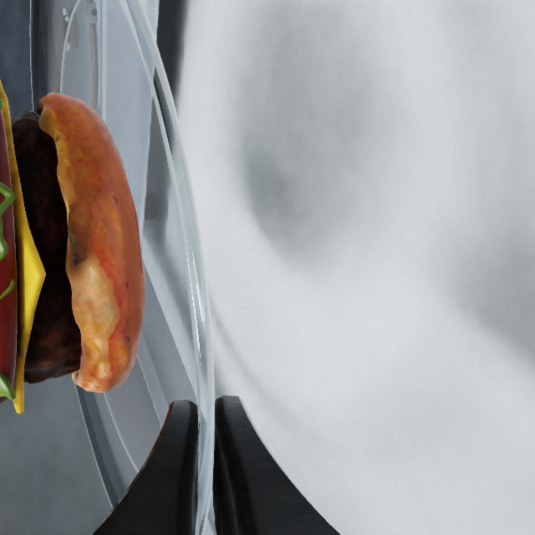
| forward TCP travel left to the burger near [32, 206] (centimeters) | 4 |
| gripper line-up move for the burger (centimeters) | 5 to the left and 5 up |
